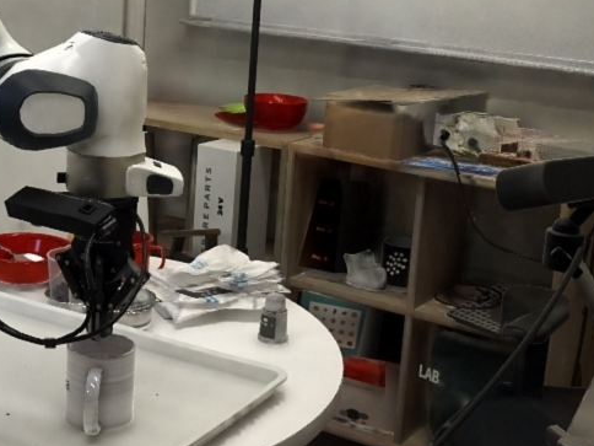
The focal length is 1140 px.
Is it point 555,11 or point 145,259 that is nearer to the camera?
point 145,259

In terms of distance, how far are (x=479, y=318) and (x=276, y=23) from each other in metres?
1.003

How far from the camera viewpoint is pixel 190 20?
3.132m

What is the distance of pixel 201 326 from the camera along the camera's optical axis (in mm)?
1708

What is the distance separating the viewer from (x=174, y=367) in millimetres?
1532

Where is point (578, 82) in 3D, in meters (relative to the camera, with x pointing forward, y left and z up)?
(2.674, -0.659, 0.328)

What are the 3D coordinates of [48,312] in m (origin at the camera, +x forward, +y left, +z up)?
(1.644, 0.361, -0.130)

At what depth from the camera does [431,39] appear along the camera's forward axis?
9.284ft

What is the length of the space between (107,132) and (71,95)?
2.53 inches

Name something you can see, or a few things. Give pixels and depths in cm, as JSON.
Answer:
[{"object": "small grey shaker", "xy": [276, 331], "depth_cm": 165.2}, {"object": "grey mug", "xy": [106, 371], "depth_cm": 130.5}, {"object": "piled cloth", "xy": [247, 270], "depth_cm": 177.8}]

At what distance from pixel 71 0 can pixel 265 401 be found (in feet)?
5.946

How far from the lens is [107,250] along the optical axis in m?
1.284

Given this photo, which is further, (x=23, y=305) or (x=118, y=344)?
(x=23, y=305)

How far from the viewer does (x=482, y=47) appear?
108.87 inches

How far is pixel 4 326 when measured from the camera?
119.0 cm

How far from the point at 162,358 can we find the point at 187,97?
5.870ft

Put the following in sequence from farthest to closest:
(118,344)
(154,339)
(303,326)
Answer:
(303,326) > (154,339) > (118,344)

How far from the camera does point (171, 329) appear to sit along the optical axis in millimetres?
1683
